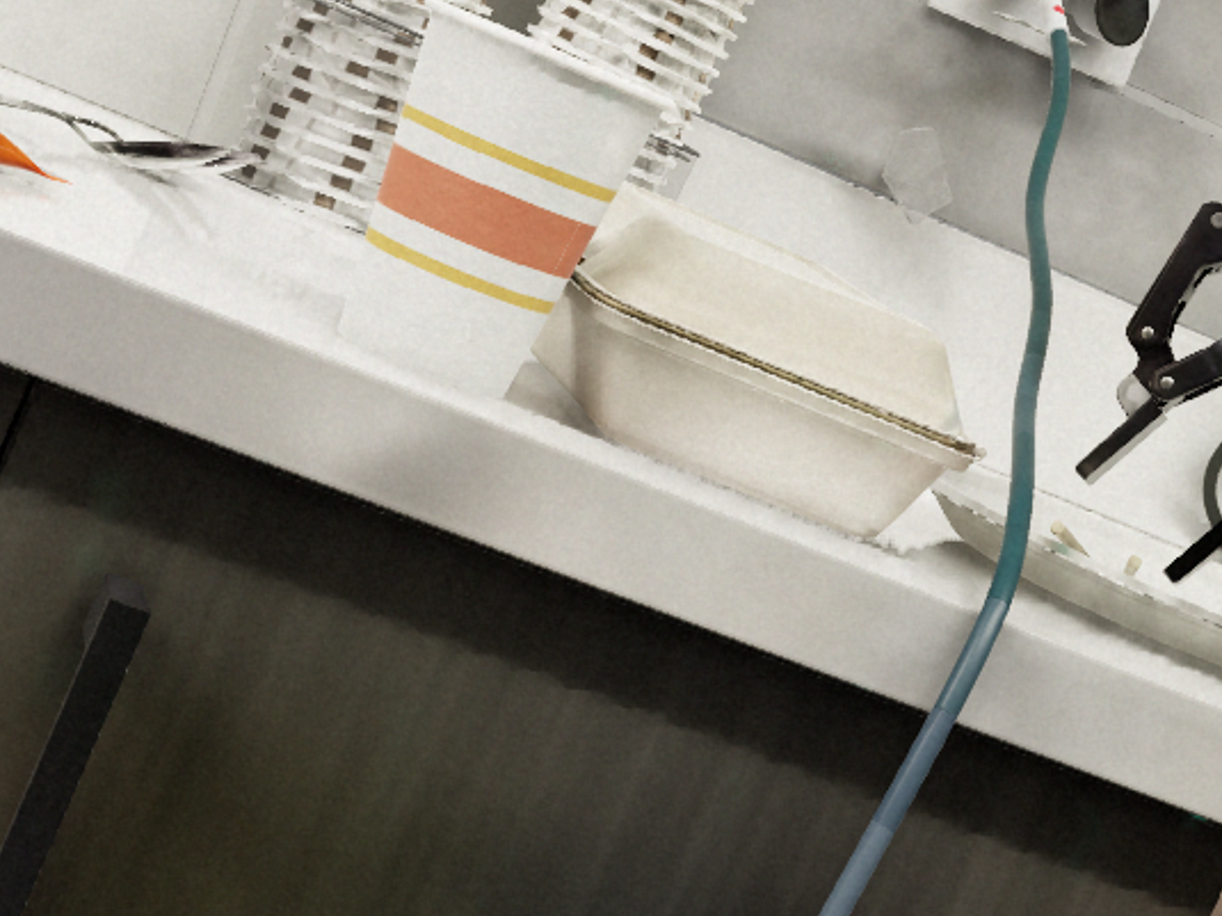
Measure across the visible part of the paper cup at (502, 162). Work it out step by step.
Physical size ≈ 11.4 cm
Opposite edges: (414, 369), (552, 48)
Size in pixels = √((552 − 414)² + (369 − 48)²) = 349 px
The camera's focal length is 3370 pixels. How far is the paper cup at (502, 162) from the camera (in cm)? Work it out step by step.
Depth = focal length × physical size ÷ size in pixels = 3370 × 11.4 ÷ 349 = 110.1 cm
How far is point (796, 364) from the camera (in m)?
1.13
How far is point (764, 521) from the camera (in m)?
1.10
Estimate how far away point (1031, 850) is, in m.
1.16
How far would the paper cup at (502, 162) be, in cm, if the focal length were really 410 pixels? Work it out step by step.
Depth = focal length × physical size ÷ size in pixels = 410 × 11.4 ÷ 349 = 13.4 cm
